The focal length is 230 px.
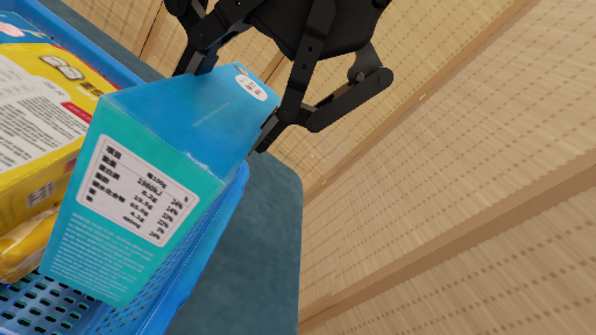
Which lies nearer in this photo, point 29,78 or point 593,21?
point 29,78

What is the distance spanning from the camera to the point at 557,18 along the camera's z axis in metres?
0.65

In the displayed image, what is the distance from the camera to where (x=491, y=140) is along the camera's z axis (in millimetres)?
641

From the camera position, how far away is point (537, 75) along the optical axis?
0.62m

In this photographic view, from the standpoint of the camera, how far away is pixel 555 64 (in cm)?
60.2

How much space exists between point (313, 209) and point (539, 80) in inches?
34.48

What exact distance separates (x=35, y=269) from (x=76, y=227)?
5.79 inches

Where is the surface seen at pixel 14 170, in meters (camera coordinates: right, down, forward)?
(-0.166, 0.002, 0.133)

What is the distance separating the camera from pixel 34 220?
0.17m

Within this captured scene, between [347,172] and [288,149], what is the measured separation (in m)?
0.30

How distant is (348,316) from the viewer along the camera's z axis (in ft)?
2.49

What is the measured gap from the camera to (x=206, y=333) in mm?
249

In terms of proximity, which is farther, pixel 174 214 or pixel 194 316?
pixel 194 316

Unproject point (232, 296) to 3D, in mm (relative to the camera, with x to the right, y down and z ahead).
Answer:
(-85, 167, 295)

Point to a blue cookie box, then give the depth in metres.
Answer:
(183, 164), 0.091 metres

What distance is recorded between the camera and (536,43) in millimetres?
660

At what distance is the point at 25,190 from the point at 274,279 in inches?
11.72

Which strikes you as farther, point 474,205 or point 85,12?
point 85,12
